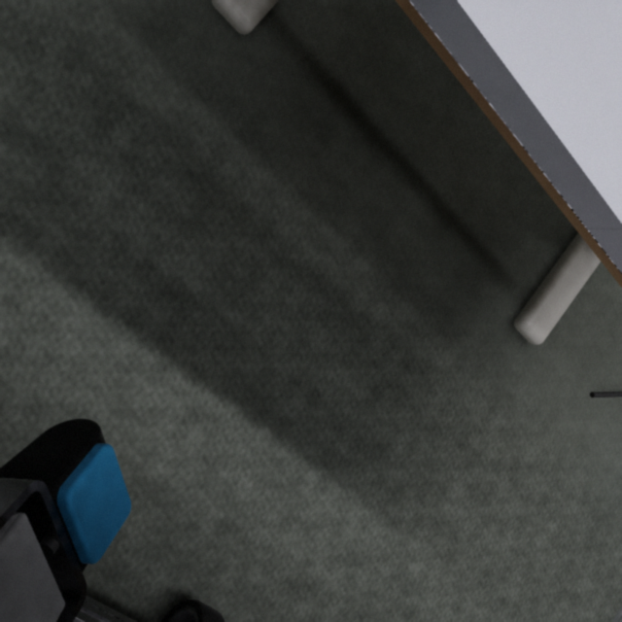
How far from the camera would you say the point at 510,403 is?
1004 millimetres

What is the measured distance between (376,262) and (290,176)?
187 millimetres

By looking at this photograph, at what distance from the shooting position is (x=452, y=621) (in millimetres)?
1023

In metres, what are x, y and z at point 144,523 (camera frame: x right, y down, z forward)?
(-0.231, 0.294, 0.789)

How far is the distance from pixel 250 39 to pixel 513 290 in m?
0.58

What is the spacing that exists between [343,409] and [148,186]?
0.43m

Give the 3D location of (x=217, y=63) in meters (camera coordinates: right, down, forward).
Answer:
(-0.122, -0.322, 0.741)

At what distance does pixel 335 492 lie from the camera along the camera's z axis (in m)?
0.90

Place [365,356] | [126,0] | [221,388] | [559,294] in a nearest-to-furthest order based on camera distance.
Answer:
1. [126,0]
2. [221,388]
3. [365,356]
4. [559,294]

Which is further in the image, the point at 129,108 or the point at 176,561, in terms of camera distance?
the point at 176,561

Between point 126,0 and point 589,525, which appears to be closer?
point 126,0

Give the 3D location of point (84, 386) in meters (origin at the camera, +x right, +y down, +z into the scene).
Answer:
(-0.293, 0.097, 0.735)

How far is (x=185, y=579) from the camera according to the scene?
2.699 feet

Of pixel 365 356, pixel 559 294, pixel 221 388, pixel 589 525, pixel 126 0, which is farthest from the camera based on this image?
pixel 589 525

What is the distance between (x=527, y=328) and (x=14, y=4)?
855 millimetres

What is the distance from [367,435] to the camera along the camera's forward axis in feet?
2.96

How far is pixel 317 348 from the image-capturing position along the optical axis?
0.85 metres

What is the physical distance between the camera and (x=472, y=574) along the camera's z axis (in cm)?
102.6

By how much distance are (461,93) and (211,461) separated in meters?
0.67

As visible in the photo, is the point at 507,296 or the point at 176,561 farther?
the point at 507,296

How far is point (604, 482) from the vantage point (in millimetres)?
1121

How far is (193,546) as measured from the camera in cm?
82.1

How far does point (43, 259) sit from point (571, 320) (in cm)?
87.0
